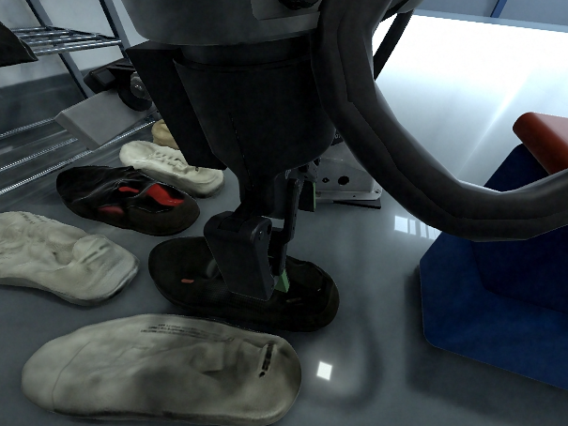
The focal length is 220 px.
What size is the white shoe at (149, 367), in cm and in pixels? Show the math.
Actual size ≈ 27.0 cm
Edge pixels: (27, 361), (302, 376)
Size in the image = √((302 - 27)² + (376 - 361)²) = 275 px
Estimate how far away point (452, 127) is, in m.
0.787
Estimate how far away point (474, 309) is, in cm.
20.2
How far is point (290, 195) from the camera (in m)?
0.141
